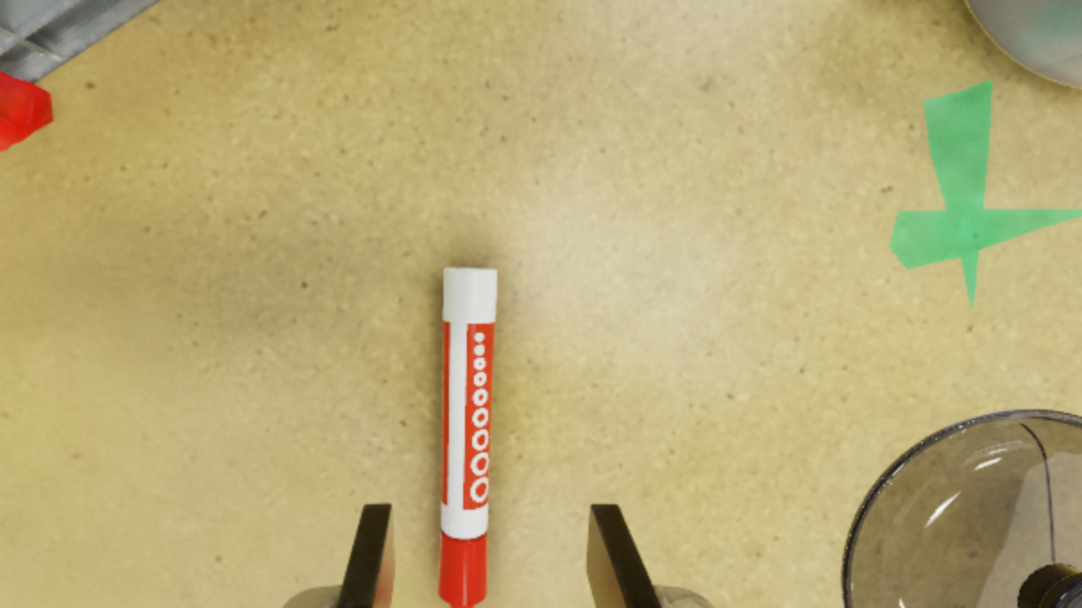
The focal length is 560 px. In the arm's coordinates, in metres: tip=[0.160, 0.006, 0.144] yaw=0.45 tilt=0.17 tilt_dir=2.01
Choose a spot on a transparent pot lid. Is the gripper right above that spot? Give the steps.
Transparent pot lid: at (1011, 506)
Where the gripper would land: (484, 464)
Error right in the image ~ 0.177 m
Error up in the image ~ -0.013 m
Image right, in the arm's axes = (cos(yaw), sin(yaw)) = (cos(0.45), sin(0.45)) = (0.900, 0.435)
Image up, in the arm's axes = (-sin(yaw), cos(yaw)) = (-0.435, 0.900)
Move = error right * image right + error up * image up = 0.177 * (0.900, 0.435) + (-0.013) * (-0.435, 0.900) = (0.165, 0.065) m
New position = tip + move = (0.160, 0.006) + (0.165, 0.065) = (0.325, 0.071) m
Distance to move = sqrt(0.165**2 + 0.065**2) = 0.177 m
Lined up (within 0.02 m)? 0.177 >= 0.02, so no
